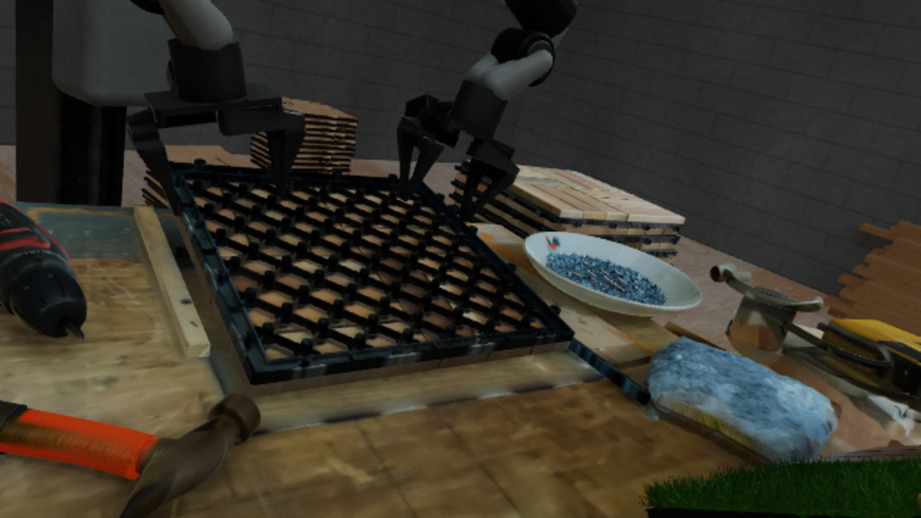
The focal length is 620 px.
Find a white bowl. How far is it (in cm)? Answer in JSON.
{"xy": [541, 242], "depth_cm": 82.5}
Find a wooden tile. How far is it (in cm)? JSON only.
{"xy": [559, 190], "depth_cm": 108.5}
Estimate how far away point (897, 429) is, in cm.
123.1
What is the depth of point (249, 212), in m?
0.60
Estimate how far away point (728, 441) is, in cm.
50.8
